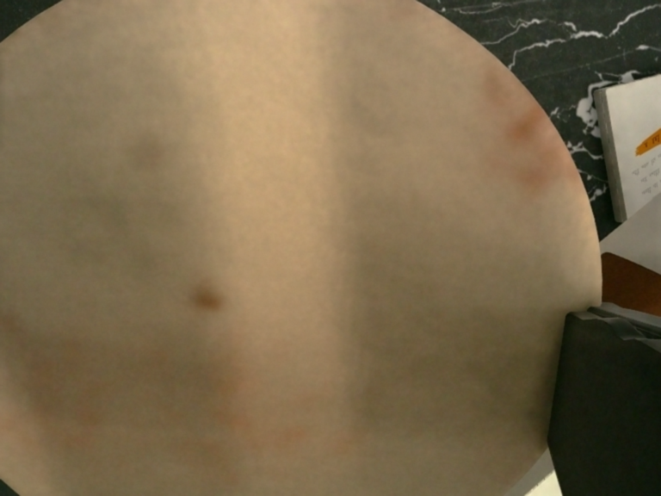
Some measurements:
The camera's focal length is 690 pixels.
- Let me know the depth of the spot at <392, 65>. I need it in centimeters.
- around 7.2 centimeters
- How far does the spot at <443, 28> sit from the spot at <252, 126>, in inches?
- around 0.9 inches
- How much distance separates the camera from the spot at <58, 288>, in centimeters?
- around 8.2 centimeters
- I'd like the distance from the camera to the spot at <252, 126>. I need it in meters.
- around 0.074 meters
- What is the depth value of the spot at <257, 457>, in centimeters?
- around 9.3 centimeters
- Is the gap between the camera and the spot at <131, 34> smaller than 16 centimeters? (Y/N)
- Y
